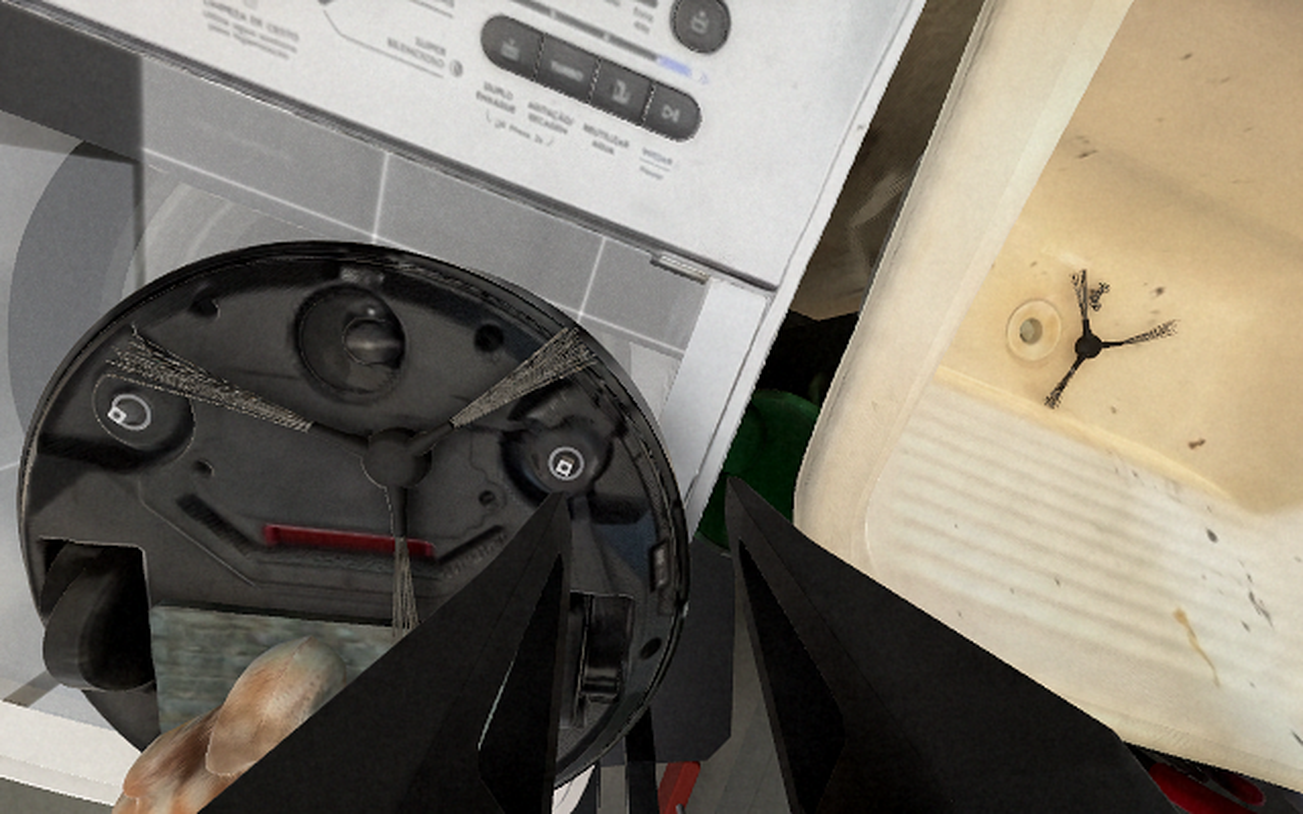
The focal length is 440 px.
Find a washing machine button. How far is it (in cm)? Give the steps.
Location: (674, 117)
Edges: (647, 103), (700, 126)
Span in the image = √((700 - 647)² + (126 - 103)²) = 58 px
Physical span ≈ 2.7 cm
Depth = focal length × physical span / span in the image = 440 × 2.7 / 58 = 20.5 cm
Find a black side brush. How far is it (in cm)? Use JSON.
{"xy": [402, 456], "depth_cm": 17.1}
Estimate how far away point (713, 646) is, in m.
1.11
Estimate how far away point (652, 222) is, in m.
0.23
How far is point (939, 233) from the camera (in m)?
0.23
